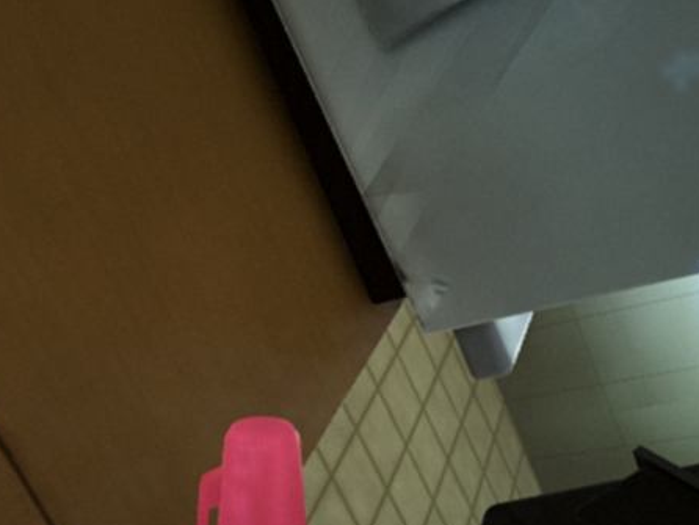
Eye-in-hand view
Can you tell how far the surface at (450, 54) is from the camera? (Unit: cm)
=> 56.3 centimeters.
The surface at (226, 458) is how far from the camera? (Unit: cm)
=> 11.9 centimeters.
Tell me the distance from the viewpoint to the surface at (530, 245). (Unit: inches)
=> 23.4 inches.
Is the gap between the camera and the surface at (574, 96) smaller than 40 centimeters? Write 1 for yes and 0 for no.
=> 0
